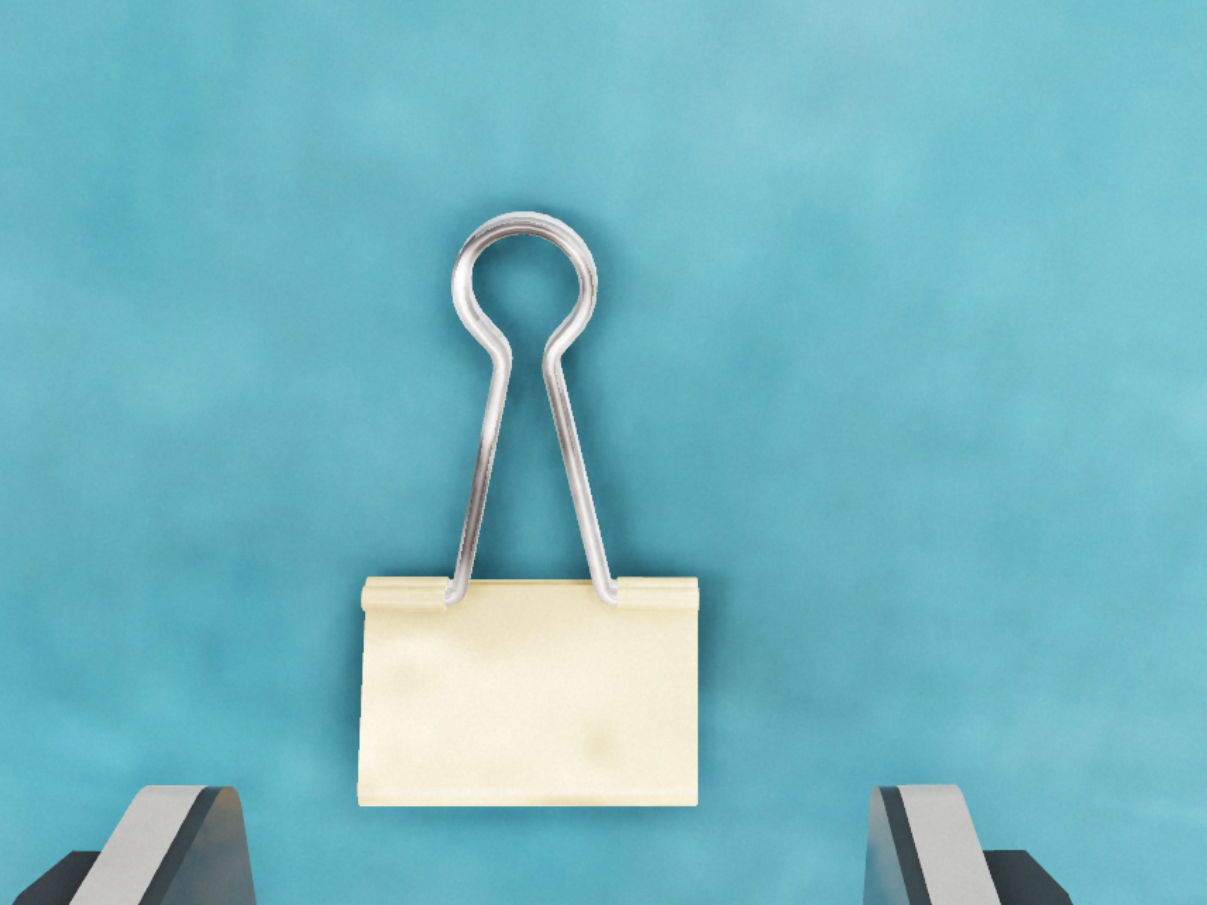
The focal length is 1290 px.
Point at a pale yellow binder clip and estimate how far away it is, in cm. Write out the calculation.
Location: (536, 697)
Edges: (528, 211), (528, 806)
Size in the image = 806 - 211 = 595 px
Real size: about 5.8 cm
Depth = focal length * real size / size in the image = 1290 * 5.8 / 595 = 12.6 cm
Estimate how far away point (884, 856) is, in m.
0.104
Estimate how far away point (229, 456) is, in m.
0.126
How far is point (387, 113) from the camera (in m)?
0.114
